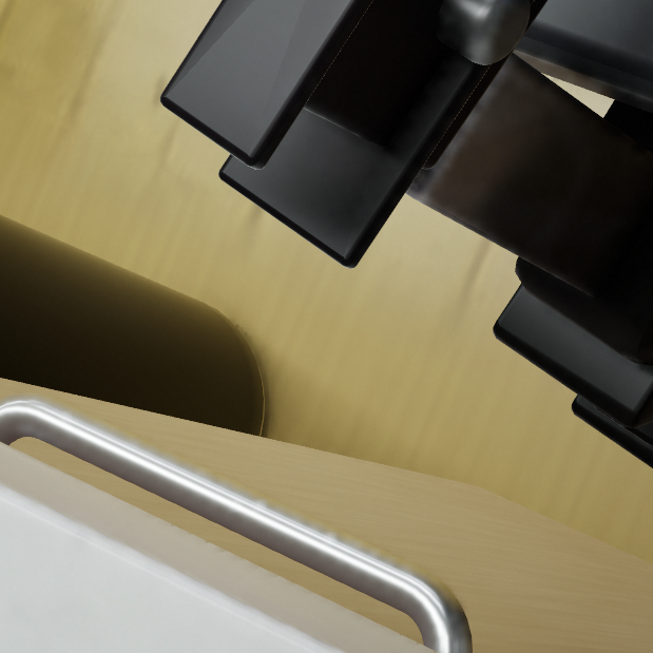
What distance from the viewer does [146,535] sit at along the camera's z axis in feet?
1.220

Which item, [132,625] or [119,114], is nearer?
[132,625]

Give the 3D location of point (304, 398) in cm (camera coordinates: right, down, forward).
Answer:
(-1.0, 3.3, 129.3)

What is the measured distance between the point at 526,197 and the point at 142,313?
0.890m

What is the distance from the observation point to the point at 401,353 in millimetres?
1275

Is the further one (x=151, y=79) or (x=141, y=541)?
(x=151, y=79)

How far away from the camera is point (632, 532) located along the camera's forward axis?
3.991 ft

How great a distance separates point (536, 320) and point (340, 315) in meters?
0.940

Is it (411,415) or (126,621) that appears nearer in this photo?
(126,621)

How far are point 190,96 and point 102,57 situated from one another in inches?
43.87

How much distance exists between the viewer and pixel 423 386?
1.268 m

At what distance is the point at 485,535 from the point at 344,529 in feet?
0.529

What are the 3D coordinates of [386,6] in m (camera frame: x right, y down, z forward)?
(0.006, -0.030, 0.261)

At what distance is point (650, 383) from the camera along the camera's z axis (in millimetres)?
344

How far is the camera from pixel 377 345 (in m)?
1.281

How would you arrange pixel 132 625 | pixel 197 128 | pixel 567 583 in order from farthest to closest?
pixel 567 583, pixel 132 625, pixel 197 128

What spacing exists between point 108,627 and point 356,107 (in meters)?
0.109

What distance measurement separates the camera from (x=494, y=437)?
4.102 feet

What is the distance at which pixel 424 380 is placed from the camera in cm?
126.9

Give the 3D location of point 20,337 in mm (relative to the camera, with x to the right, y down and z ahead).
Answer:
(-117, 4, 1078)

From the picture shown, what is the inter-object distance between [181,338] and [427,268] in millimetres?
125

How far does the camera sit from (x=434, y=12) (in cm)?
26.8

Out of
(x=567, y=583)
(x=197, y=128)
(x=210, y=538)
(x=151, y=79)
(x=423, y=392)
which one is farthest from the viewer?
(x=151, y=79)
